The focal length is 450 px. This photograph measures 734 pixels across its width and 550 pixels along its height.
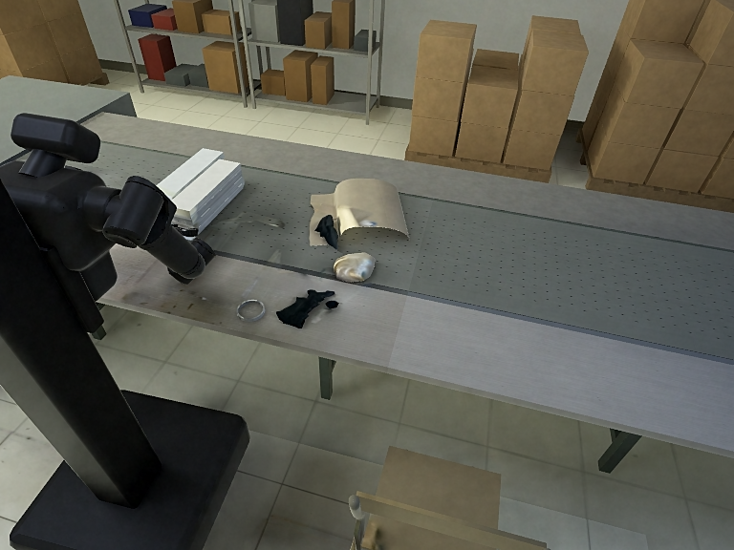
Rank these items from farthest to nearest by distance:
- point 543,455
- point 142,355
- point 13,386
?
point 142,355 → point 543,455 → point 13,386

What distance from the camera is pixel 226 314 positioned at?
144.1 centimetres

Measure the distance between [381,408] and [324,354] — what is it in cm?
87.9

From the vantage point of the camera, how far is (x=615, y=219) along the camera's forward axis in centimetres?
193.0

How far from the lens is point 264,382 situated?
2.20 meters

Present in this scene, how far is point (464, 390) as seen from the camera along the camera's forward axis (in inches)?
50.56

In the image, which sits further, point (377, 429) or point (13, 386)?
point (377, 429)

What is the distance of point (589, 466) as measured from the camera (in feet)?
6.38

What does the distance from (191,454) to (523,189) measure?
1.77 meters

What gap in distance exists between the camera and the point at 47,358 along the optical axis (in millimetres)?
1030

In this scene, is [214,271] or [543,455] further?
[543,455]

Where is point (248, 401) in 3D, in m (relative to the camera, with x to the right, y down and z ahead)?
(-0.552, 0.592, 2.120)

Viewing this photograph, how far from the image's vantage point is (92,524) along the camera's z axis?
4.792 ft

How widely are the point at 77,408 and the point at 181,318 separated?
0.38m

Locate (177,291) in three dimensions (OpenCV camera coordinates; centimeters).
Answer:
(-63.2, 5.6, 151.0)

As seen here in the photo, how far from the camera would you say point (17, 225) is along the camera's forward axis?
90.2 centimetres

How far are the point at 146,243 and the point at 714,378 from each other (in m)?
1.59
